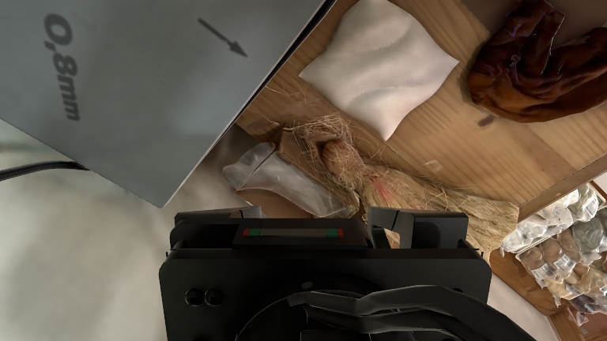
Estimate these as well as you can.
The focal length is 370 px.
Query: Is the white plastic package located at (536,220) farther from the camera than the small cardboard box located at (303,148)?
Result: Yep
Query: Is the white cloth located at (372,35) farther from the camera than the brown plastic package located at (537,260)?
Result: Nope
Query: Is the brown rag located at (546,84) farther from the camera than the tan plastic package located at (595,281)?
Result: Nope
Query: Is the spot at pixel (574,196) farther from the camera than the spot at pixel (267,233)?
Result: Yep
Query: Is the spot at pixel (177,4) farther from the camera than the spot at pixel (241,282)?
Result: Yep
Query: Is the spot at pixel (246,287) farther from the camera than the spot at pixel (437,214)?
Result: Nope
Query: Estimate the true distance between the tan plastic package located at (595,281) and the small cardboard box located at (303,148).
Result: 858 millimetres
